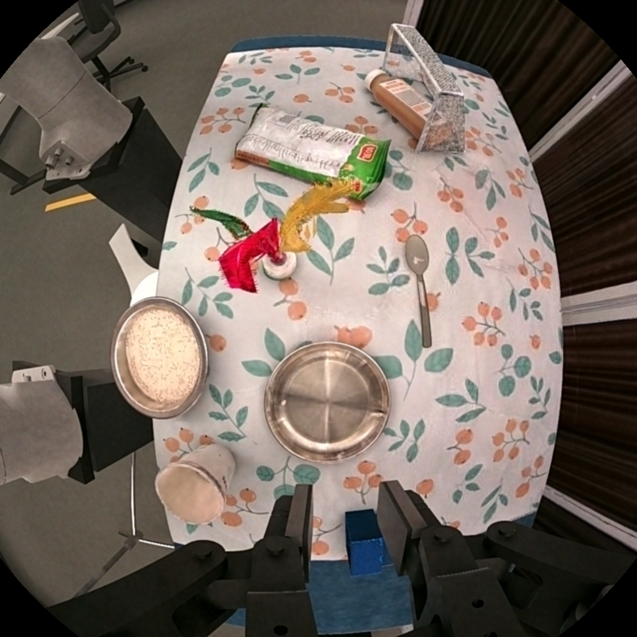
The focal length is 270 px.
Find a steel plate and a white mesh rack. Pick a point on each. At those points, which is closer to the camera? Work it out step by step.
Steel plate: pixel (338, 407), depth ≈ 29.5 cm
White mesh rack: pixel (433, 83), depth ≈ 21.3 cm
Comparison: 21.3 < 29.5
Answer: white mesh rack
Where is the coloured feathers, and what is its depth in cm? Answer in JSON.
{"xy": [282, 253], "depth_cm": 27.7}
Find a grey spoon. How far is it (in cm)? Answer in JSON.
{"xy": [418, 249], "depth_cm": 31.2}
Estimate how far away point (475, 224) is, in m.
0.321
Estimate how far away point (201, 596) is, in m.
0.040
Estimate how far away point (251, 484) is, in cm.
28.5
